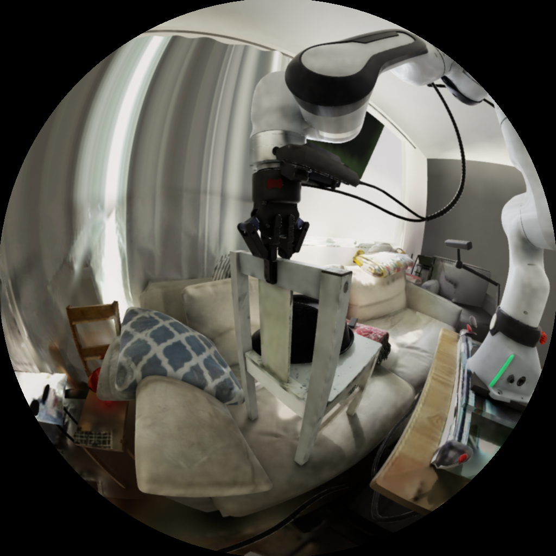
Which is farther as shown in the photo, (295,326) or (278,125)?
(295,326)

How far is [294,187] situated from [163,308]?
2.747 ft

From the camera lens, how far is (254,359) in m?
0.418

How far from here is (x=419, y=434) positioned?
175mm

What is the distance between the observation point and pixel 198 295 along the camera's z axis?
0.716m

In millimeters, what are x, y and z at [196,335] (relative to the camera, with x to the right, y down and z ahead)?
(-288, 204, 618)

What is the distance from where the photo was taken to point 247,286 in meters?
0.410

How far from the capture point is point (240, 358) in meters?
0.460

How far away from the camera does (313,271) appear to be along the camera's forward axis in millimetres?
245

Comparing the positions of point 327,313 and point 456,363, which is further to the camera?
point 456,363

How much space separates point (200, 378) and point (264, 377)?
21.6 cm

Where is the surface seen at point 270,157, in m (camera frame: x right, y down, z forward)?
(-0.010, -0.159, 0.221)

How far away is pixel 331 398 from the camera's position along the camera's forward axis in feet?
0.984

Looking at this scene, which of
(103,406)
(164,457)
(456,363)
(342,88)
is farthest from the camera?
(103,406)

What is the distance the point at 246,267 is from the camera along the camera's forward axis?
1.198ft

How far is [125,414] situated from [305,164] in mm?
874

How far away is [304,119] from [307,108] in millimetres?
65
